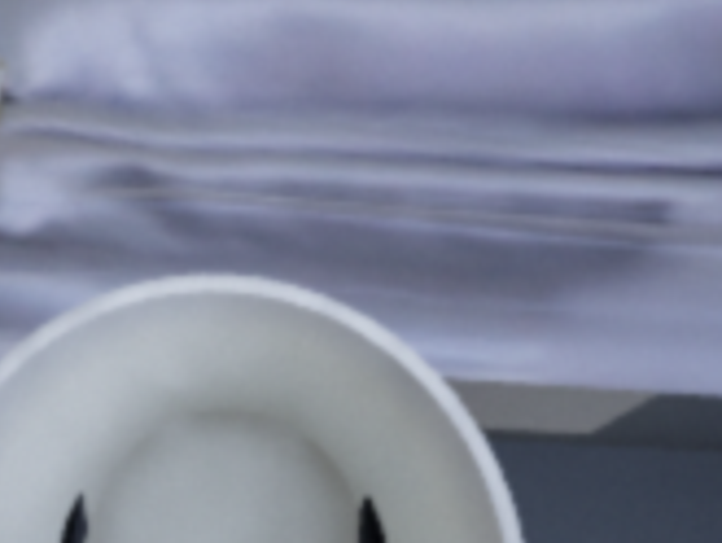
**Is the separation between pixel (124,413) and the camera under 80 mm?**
Nope

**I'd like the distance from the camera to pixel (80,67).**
About 856 mm

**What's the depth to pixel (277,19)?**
About 953 mm

